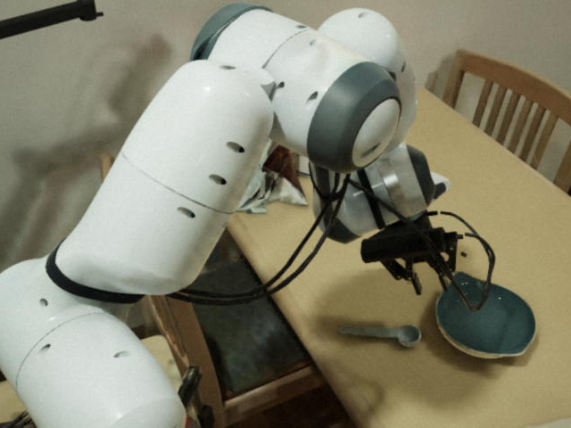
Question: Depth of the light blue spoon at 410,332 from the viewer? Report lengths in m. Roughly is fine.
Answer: 1.22 m.

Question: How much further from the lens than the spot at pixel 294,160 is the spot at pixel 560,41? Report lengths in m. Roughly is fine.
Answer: 0.65 m.

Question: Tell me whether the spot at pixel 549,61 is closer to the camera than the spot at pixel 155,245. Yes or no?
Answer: No.

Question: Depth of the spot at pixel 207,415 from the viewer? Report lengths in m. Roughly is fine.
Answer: 1.06 m.

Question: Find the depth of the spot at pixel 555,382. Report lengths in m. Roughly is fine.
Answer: 1.14 m.

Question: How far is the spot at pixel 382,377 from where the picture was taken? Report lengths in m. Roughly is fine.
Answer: 1.15 m.

